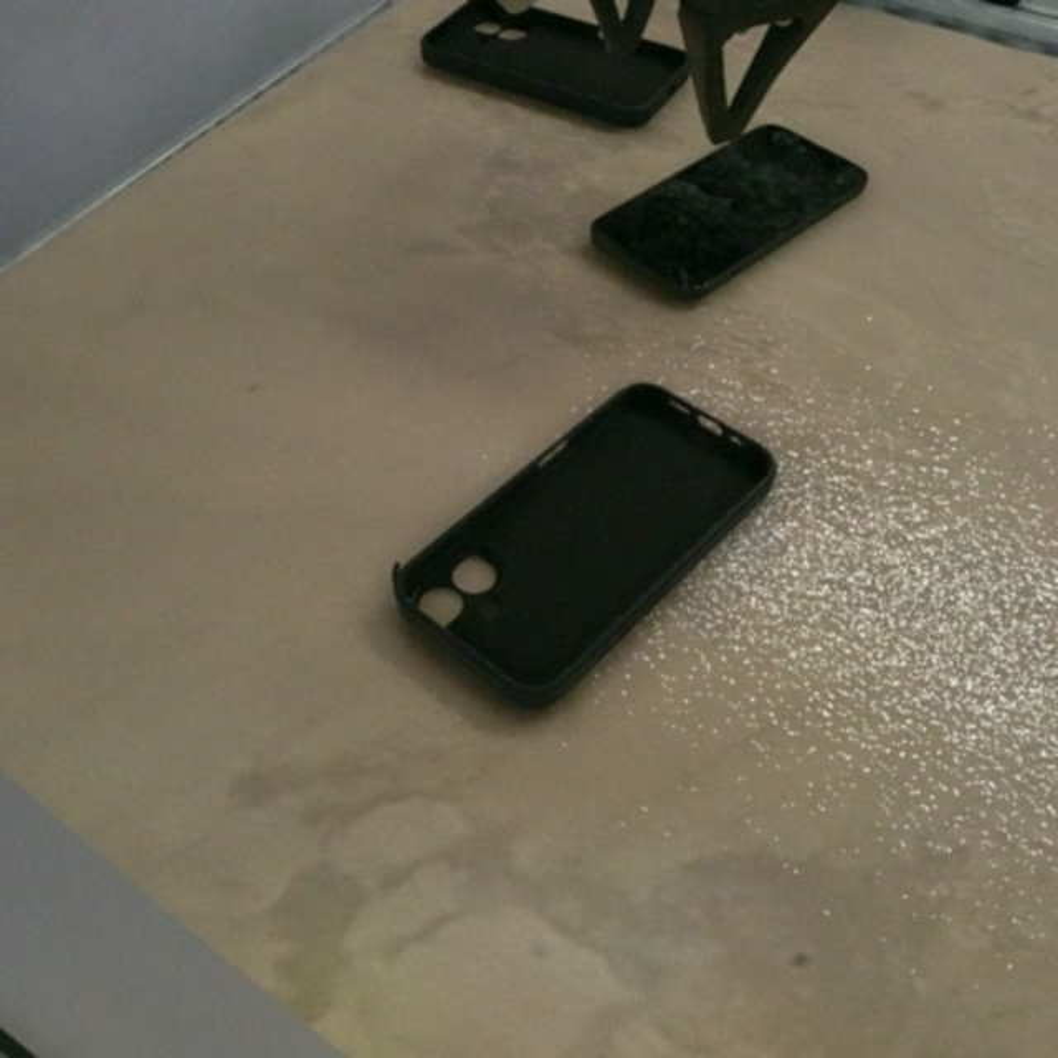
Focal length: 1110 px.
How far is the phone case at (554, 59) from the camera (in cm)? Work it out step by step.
Actual span ≈ 15.5 cm
Opposite edges: (434, 25), (674, 94)
Apparent span = √((674 − 434)² + (94 − 25)²) = 250 px
Depth = focal length × actual span / apparent span = 1110 × 15.5 / 250 = 68.8 cm
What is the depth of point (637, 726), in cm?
37.6
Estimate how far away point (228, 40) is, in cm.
72.2
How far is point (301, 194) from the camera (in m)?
0.58
